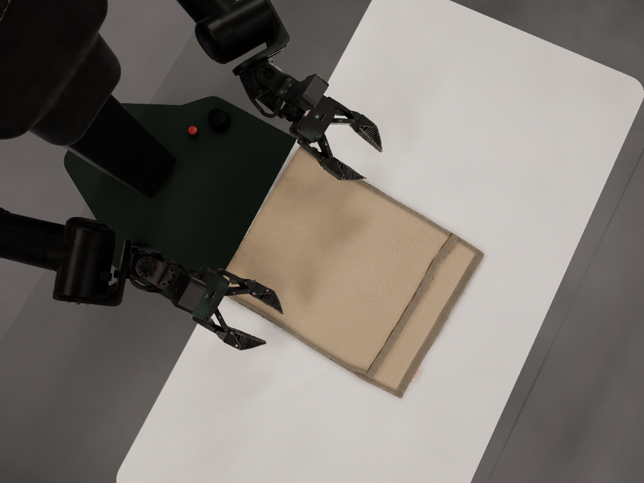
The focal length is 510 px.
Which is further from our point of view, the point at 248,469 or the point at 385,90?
the point at 385,90

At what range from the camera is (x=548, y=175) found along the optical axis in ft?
3.372

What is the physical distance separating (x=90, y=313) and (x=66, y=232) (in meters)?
1.162

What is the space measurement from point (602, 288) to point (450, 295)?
1.046 m

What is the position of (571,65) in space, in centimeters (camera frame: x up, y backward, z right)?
(36.4, -106.2, 51.7)

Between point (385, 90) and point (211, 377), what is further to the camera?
point (385, 90)

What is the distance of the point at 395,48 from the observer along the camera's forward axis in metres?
1.090

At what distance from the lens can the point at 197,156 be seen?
1563 millimetres

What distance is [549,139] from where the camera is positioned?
1040 millimetres

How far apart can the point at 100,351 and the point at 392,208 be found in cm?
128.3

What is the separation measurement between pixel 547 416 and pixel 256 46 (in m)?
1.503

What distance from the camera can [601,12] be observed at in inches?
75.86

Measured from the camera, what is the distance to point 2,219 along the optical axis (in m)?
0.816

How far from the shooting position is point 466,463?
949 mm

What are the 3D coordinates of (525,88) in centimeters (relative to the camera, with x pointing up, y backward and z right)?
(31.5, -106.0, 42.0)

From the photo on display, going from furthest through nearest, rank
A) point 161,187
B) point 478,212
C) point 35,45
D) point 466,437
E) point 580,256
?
point 580,256 → point 161,187 → point 478,212 → point 466,437 → point 35,45

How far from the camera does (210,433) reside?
98.4 cm

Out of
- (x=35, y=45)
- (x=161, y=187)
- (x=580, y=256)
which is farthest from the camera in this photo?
(x=580, y=256)

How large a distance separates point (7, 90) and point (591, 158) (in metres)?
1.004

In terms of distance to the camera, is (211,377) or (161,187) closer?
(211,377)

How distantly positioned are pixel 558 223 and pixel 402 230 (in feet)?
1.001

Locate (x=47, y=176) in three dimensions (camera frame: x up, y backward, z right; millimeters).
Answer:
(243, -1917, -1025)

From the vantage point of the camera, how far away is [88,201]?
1557 millimetres
